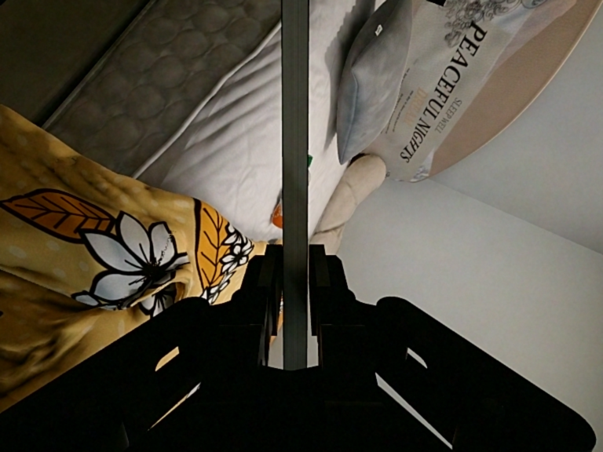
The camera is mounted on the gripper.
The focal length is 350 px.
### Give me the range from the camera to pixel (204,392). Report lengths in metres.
~0.075 metres

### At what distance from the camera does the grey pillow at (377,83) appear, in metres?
~0.827 metres

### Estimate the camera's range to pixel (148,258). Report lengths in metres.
~0.449 metres

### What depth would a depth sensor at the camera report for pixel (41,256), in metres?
~0.423 metres

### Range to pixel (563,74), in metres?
~1.299 metres

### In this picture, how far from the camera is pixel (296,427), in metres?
~0.075 metres

